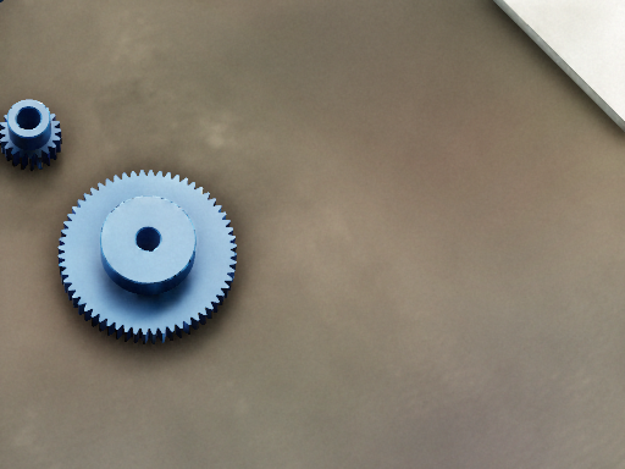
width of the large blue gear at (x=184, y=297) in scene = 0.062 m
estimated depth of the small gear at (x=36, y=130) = 0.667 m
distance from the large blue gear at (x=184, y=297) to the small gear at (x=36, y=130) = 0.080 m
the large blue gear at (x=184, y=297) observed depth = 0.659 m
